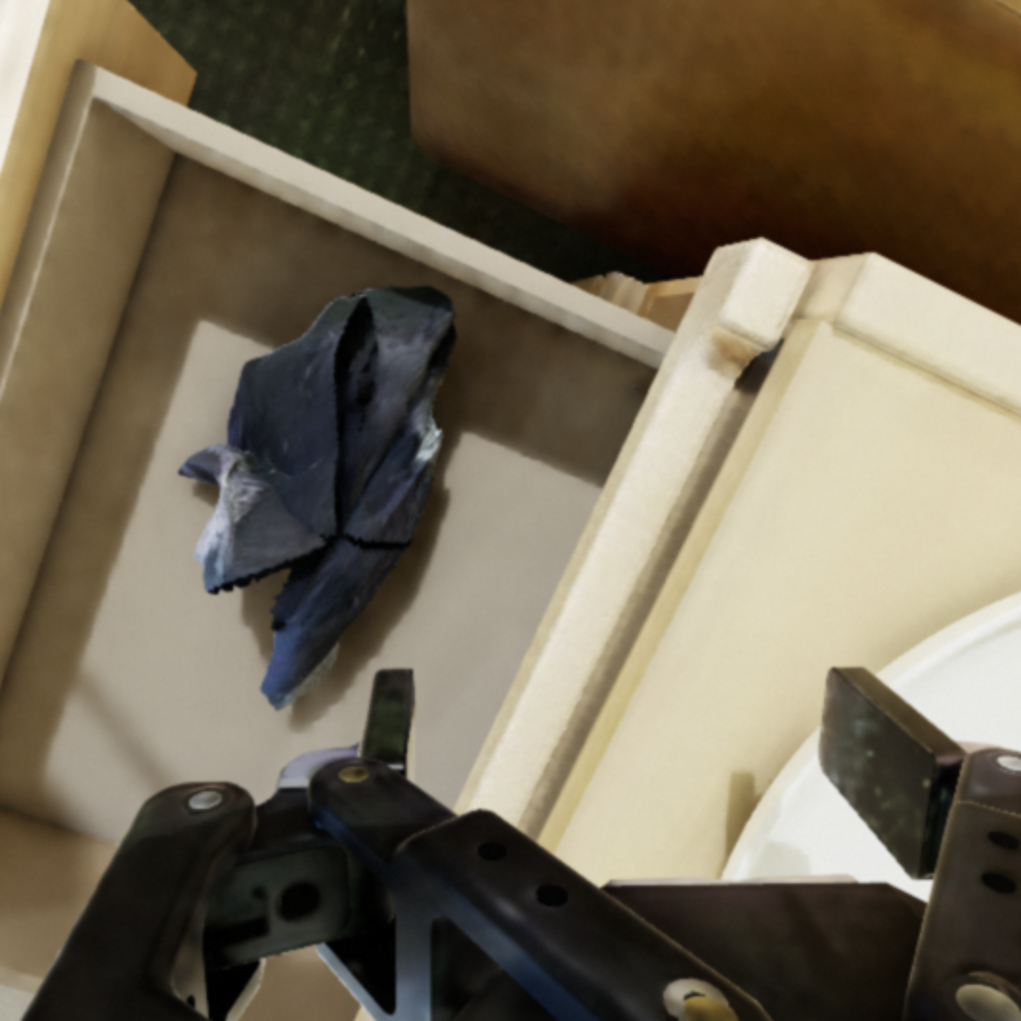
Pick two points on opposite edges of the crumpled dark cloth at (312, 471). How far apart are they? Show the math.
Actual size: about 9.5 cm
Edge pixels: (227, 419), (414, 535)
Size in pixels = sqrt((414 - 227)^2 + (535 - 419)^2) = 220 px
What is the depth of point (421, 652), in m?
0.418
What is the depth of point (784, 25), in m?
0.284
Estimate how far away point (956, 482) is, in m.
0.231
